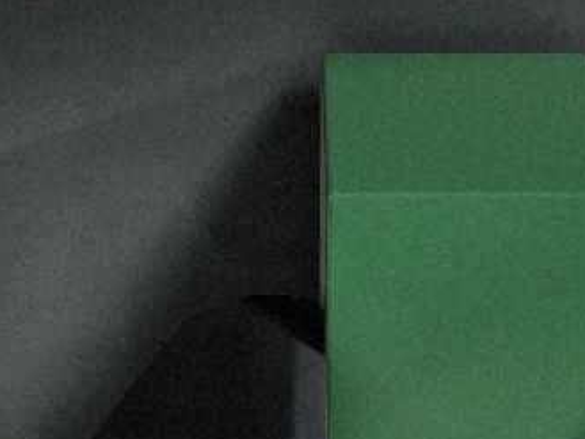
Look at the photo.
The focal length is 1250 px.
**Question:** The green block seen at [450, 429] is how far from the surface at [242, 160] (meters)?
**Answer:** 0.047 metres

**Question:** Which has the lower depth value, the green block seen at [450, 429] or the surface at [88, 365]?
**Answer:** the green block seen at [450, 429]

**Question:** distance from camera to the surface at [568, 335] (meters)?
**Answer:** 0.094 metres

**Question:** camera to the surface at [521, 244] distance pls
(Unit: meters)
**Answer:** 0.091 metres

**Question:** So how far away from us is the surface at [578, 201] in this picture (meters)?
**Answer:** 0.090 metres

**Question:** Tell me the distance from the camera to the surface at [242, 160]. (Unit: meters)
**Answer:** 0.135 metres

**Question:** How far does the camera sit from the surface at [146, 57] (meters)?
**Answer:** 0.131 metres

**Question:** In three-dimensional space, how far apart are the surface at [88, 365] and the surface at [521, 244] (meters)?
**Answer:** 0.067 metres

